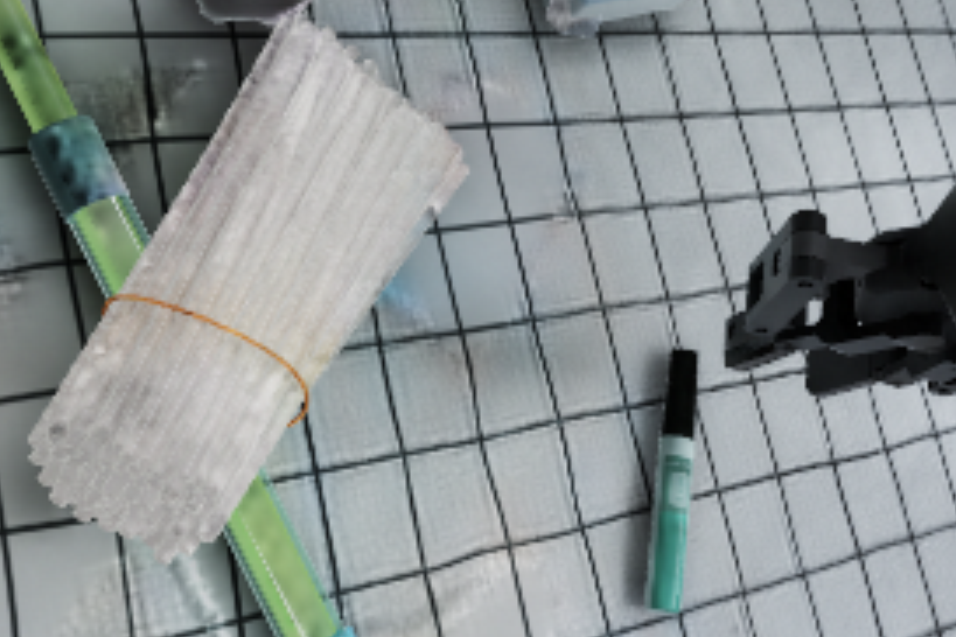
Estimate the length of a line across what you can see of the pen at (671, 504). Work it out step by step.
True size ≈ 7.5 cm
Opposite edges: (662, 612), (678, 437)
Size in the image = √((678 − 662)² + (612 − 437)²) = 176 px
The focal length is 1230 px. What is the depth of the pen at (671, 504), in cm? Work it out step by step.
Depth = focal length × true size / size in the image = 1230 × 7.5 / 176 = 52.4 cm
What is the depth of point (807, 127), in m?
0.672
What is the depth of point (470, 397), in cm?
52.3
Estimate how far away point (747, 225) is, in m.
0.629
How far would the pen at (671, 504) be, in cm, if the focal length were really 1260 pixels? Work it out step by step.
Depth = focal length × true size / size in the image = 1260 × 7.5 / 176 = 53.7 cm
